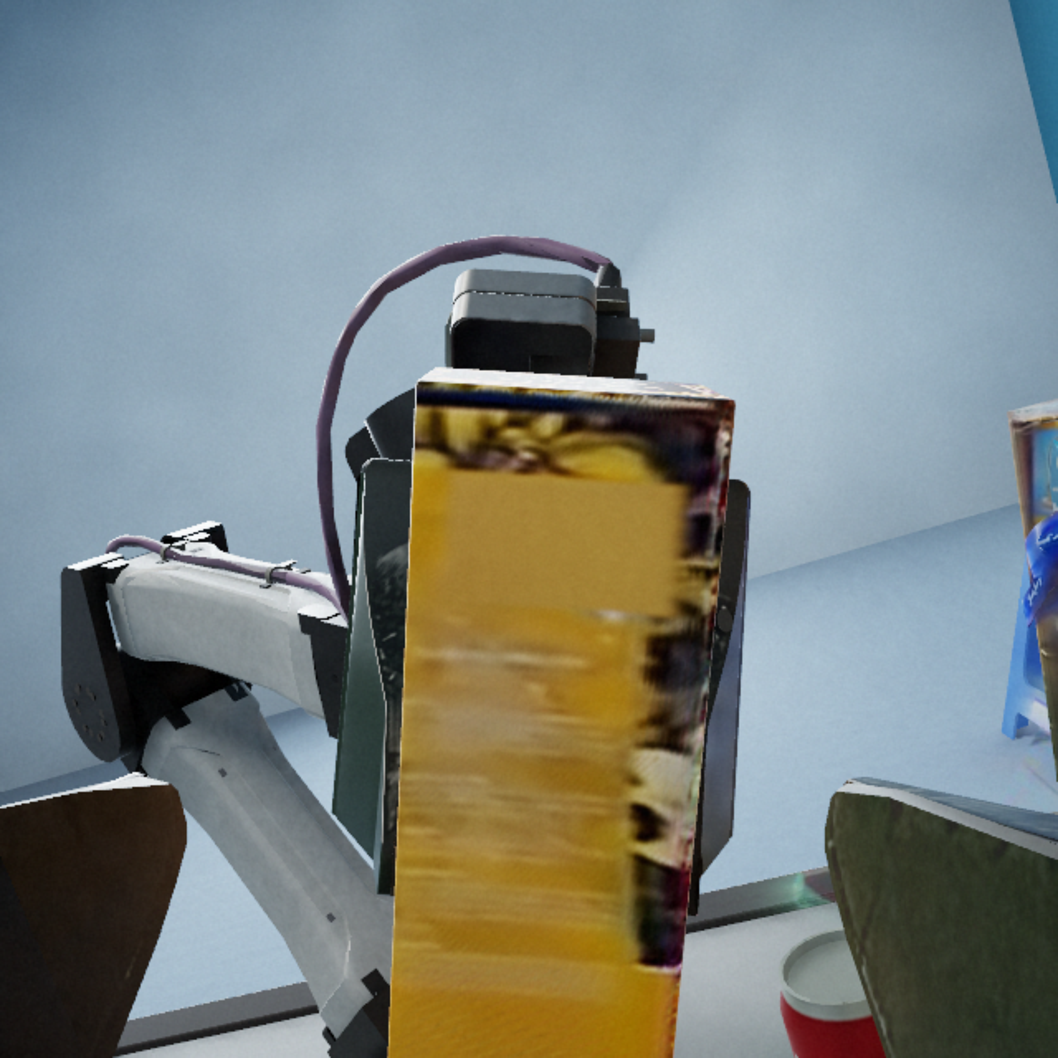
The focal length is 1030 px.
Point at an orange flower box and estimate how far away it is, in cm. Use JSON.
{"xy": [579, 620], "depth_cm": 16.4}
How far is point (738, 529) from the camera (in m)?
0.287
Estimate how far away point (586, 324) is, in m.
0.287
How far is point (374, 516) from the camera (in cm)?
28.5
